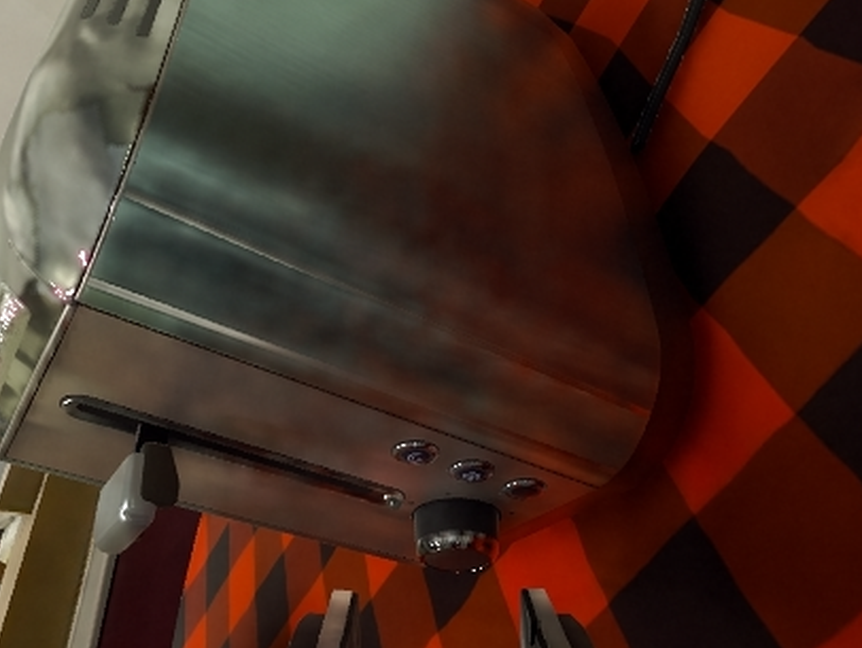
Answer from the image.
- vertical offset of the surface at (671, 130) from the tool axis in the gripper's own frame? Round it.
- It's 15 cm up in the gripper's frame.
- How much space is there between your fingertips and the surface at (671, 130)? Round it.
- About 18 cm straight-line.
